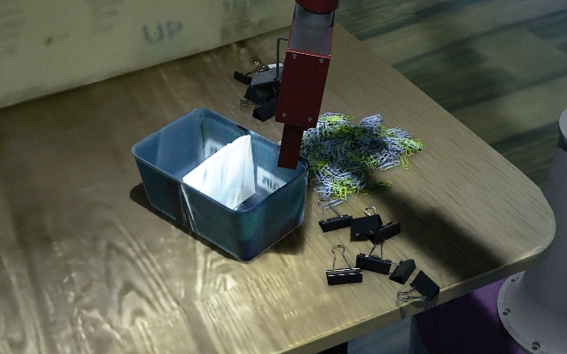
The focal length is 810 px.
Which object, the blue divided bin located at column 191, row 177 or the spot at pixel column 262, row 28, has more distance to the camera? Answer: The spot at pixel column 262, row 28, it's more distant.
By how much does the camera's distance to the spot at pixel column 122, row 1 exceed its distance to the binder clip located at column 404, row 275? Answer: It's 31.8 cm farther away.
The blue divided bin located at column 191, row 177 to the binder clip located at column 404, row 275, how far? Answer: I get 28.5 cm.
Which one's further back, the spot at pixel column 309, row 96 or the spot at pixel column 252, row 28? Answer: Looks like the spot at pixel column 252, row 28.
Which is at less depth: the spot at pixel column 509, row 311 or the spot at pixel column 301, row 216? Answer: The spot at pixel column 301, row 216 is nearer the lens.
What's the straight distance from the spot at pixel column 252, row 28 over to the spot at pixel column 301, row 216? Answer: Best guess: 52.1 cm.
